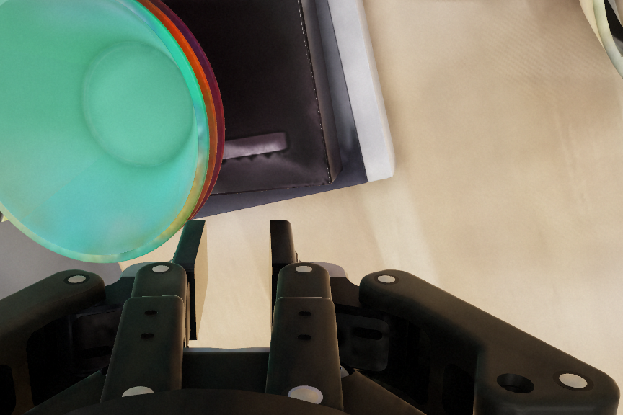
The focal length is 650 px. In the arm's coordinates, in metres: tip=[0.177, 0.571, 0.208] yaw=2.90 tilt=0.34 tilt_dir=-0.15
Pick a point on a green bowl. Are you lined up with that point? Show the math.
Green bowl: pixel (65, 145)
Going straight down, the gripper lands at: (342, 137)
Error right in the image ≈ -0.127 m
Error up in the image ≈ 0.000 m
Image right, in the arm's axes = (cos(yaw), sin(yaw)) = (cos(2.90), sin(2.90)) = (-0.971, 0.239)
Image up, in the arm's axes = (-sin(yaw), cos(yaw)) = (-0.239, -0.971)
Move = error right × image right + error up × image up = -0.127 × (-0.971, 0.239) + 0.000 × (-0.239, -0.971) = (0.123, -0.030) m
Target = tip + move = (0.177, 0.571) + (0.123, -0.030) = (0.300, 0.541) m
Length of the move = √(0.123² + (-0.030)²) = 0.127 m
Lined up (within 0.02 m)? 0.127 ≥ 0.02, so no
